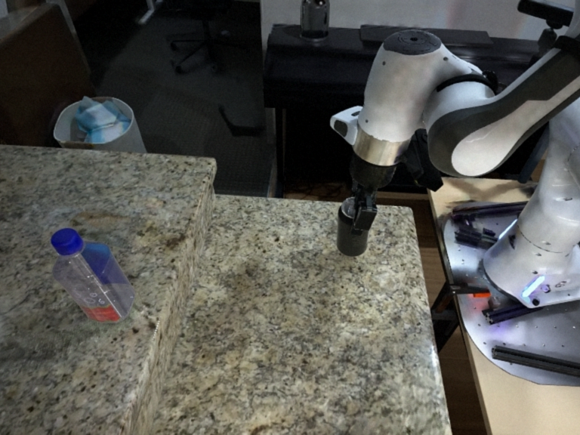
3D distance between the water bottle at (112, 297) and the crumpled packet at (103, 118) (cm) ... 180.6
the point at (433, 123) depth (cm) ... 47.8
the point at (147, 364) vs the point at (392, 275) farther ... point at (392, 275)
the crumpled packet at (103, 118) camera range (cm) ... 208.7
